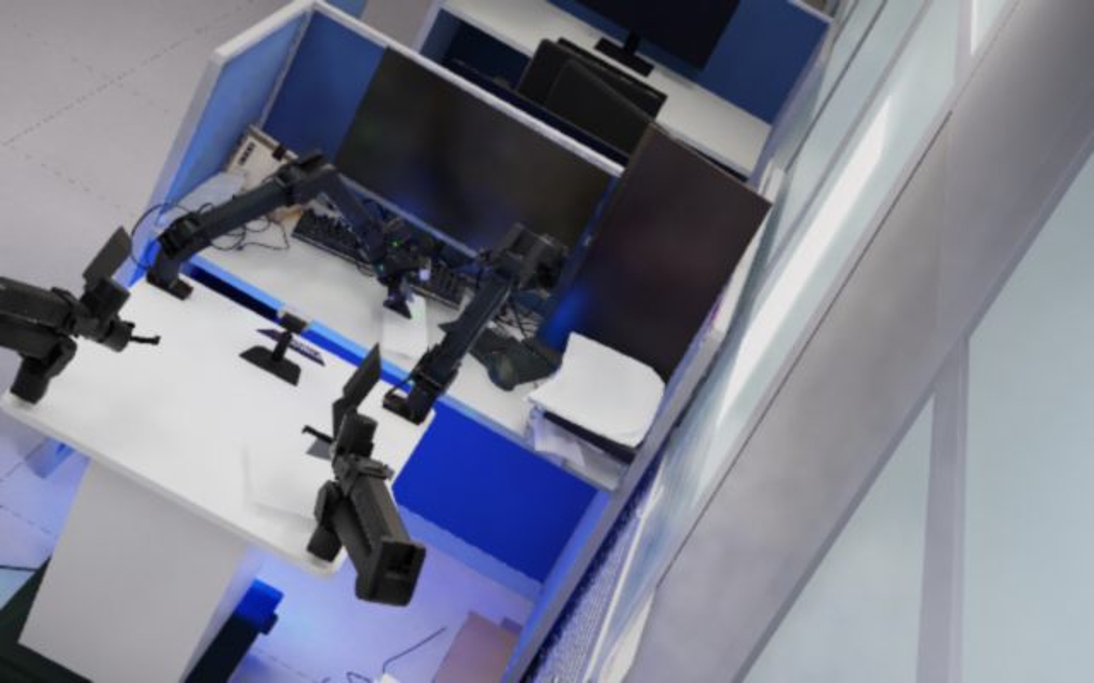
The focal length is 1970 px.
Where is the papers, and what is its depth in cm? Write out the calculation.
Location: (612, 398)
Endpoints: (560, 371), (654, 414)
Size in the image = sqrt((654 - 560)^2 + (414 - 371)^2) = 103 px
Physical size: about 23.5 cm
Distance = focal length * physical size / size in the image = 1970 * 23.5 / 103 = 449.5 cm
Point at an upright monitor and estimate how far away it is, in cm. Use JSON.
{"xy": [631, 301], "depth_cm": 467.1}
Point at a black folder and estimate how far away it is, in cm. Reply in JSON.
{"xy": [604, 443], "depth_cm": 431.7}
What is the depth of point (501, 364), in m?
4.547
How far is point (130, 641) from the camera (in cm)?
383.5
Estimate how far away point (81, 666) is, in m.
3.877
